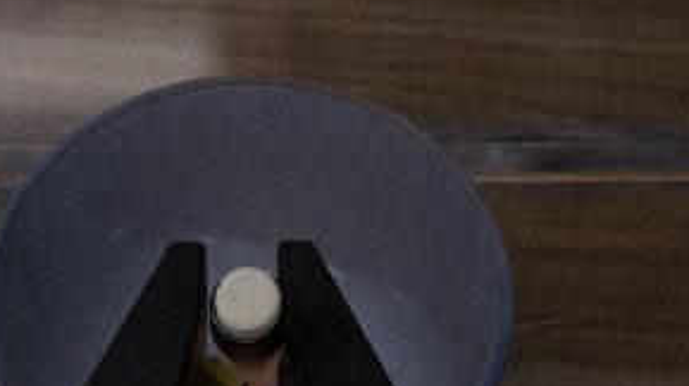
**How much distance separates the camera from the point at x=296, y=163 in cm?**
Roughly 22.1 centimeters.

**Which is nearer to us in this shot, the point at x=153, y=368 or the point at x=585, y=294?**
I'd say the point at x=153, y=368.

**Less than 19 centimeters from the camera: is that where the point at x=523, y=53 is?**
no

